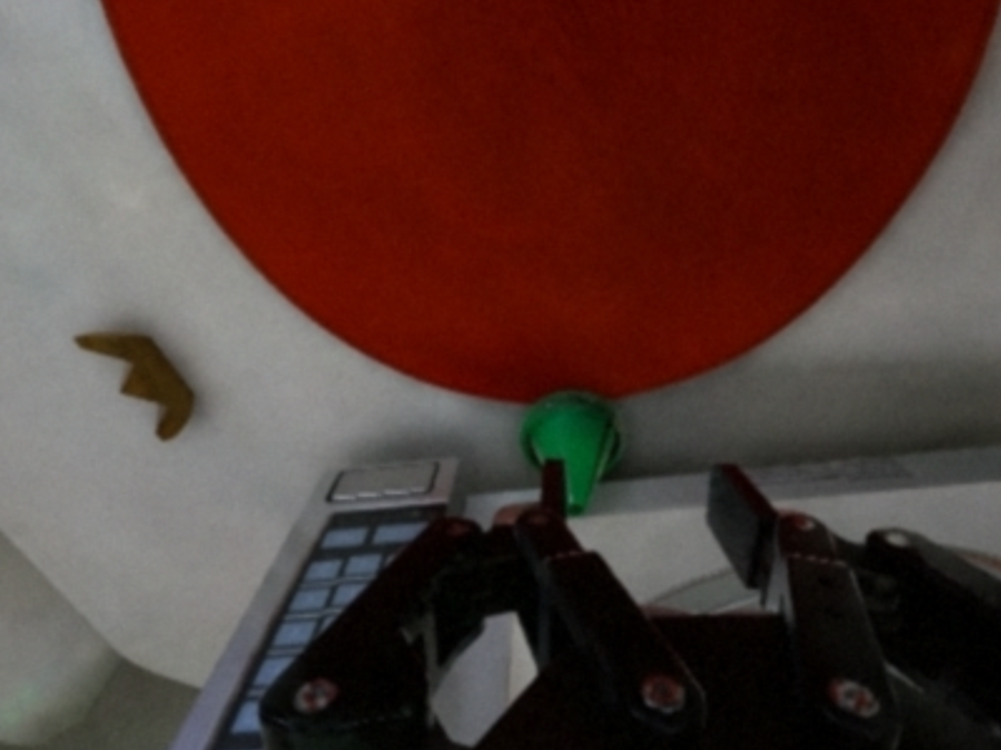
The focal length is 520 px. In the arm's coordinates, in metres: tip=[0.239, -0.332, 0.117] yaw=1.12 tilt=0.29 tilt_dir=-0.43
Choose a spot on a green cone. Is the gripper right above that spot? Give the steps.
Green cone: pixel (550, 420)
Where the gripper would land: (603, 306)
Offset right in the image ~ -0.029 m
Offset up in the image ~ -0.071 m
Image right, in the arm's axes = (cos(yaw), sin(yaw)) = (cos(1.12), sin(1.12)) = (0.436, 0.900)
Image up, in the arm's axes = (-sin(yaw), cos(yaw)) = (-0.900, 0.436)
Move = offset right * image right + offset up * image up = -0.029 * (0.436, 0.900) + (-0.071) * (-0.900, 0.436) = (0.051, -0.057) m
New position = tip + move = (0.239, -0.332) + (0.051, -0.057) = (0.290, -0.389) m
Length of the move = sqrt(0.051**2 + (-0.057)**2) = 0.076 m
Lined up (within 0.02 m)? 0.076 >= 0.02, so no
